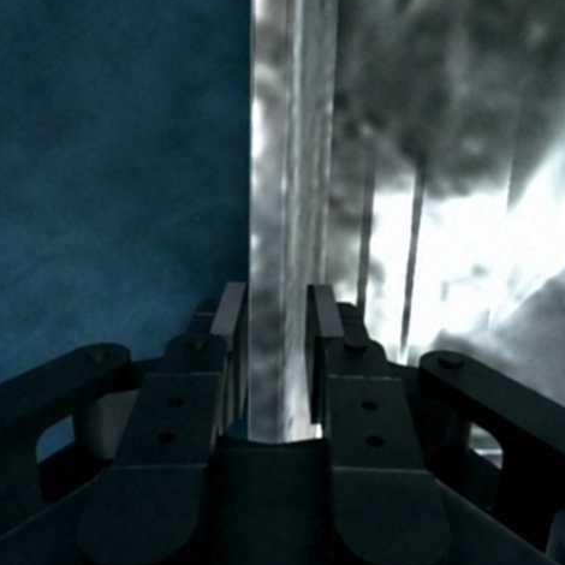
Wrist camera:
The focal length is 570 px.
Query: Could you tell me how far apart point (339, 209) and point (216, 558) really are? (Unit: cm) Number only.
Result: 10.7
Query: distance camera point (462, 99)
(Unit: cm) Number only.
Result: 14.9
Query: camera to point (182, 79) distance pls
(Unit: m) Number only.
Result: 0.161
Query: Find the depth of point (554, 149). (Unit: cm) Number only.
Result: 15.6
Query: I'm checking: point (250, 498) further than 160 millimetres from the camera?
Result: no
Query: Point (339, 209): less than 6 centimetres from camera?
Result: no
